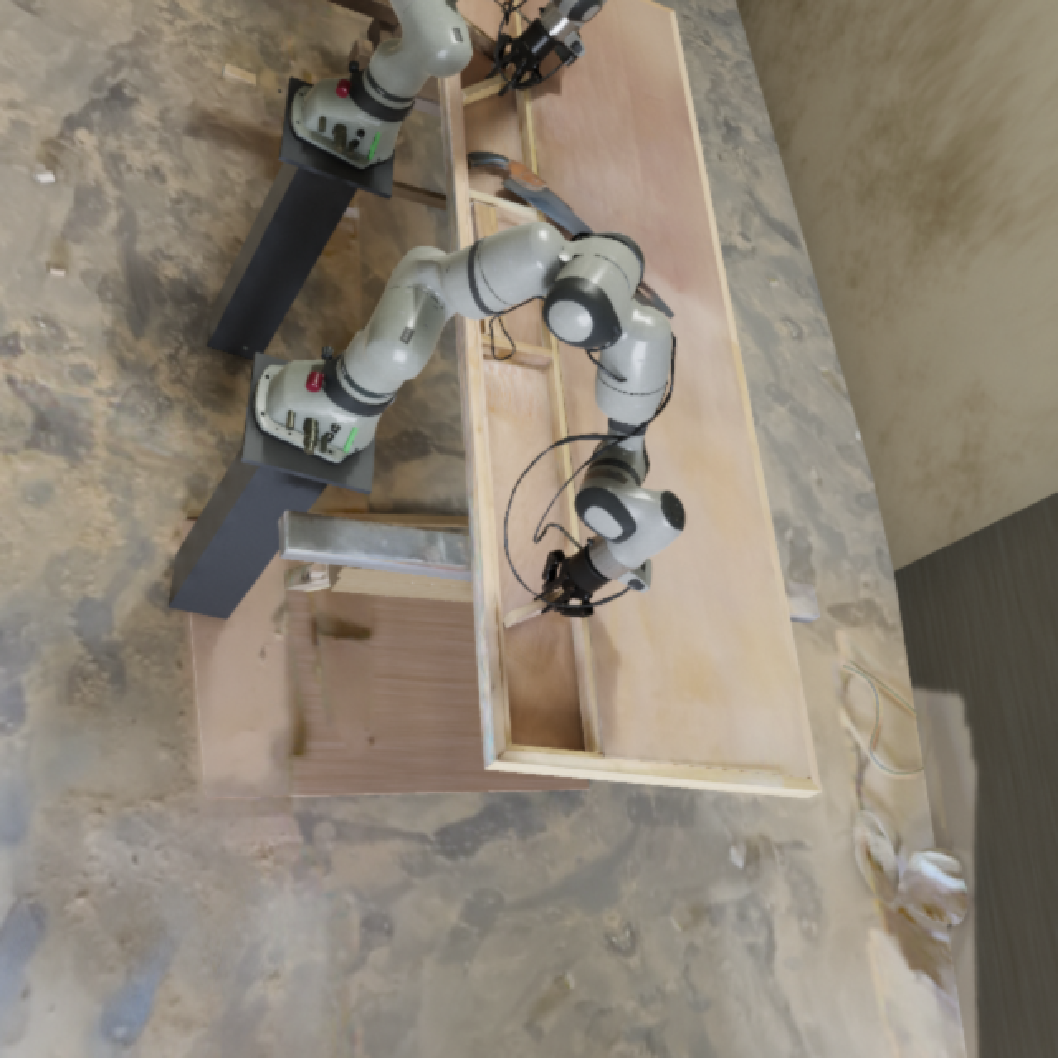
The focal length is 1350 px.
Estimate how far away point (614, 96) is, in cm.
325.0
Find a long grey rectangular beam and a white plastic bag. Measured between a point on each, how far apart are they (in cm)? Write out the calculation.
Long grey rectangular beam: pixel (394, 566), depth ≈ 241.7 cm
White plastic bag: pixel (944, 891), depth ≈ 348.9 cm
Gap in the image plane ≈ 157.2 cm
Depth gap = 348.9 - 241.7 = 107.2 cm
Distance = sqrt(gap in the image plane^2 + depth gap^2) = sqrt(157.2^2 + 107.2^2) = 190.3 cm
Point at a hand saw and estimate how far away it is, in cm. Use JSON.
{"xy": [531, 189], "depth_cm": 294.4}
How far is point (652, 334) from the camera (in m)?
1.991
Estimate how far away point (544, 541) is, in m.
2.571
